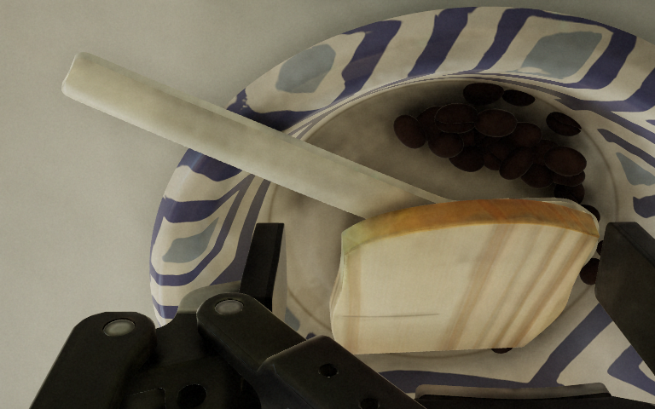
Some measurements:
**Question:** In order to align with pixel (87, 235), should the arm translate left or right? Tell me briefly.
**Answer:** Left, judging by the image.

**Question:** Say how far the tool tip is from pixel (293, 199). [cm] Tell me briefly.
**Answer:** My estimate: 4.1 cm.

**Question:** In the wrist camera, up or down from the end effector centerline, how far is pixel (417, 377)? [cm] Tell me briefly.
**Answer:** Looks like 5.9 cm down.

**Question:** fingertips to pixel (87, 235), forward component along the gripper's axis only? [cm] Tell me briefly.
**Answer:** About 2.0 cm, forward only.

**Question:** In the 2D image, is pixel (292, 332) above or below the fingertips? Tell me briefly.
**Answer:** Pixel (292, 332) appears below the fingertips in the 2D image.

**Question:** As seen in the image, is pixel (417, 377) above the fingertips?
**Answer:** No.

